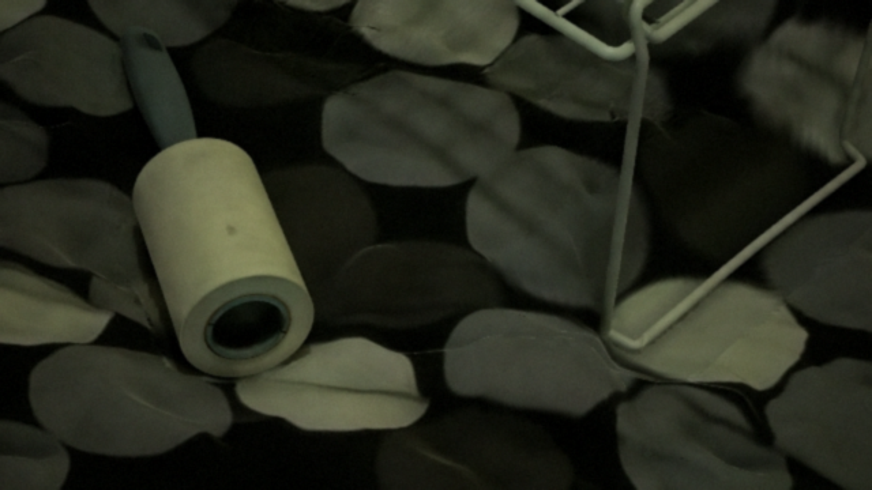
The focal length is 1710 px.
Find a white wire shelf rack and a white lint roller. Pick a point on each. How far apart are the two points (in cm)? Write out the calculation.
White wire shelf rack: pixel (627, 170), depth: about 76.3 cm
White lint roller: pixel (251, 290), depth: about 74.5 cm
Difference across the image: about 17.4 cm
Depth difference = 76.3 - 74.5 = 1.8 cm
Straight-line distance = sqrt(difference across the image^2 + depth difference^2) = sqrt(17.4^2 + 1.8^2) = 17.5 cm
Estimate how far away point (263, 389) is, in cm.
77.3
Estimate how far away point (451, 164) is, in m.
0.857
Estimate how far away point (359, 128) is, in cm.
88.0
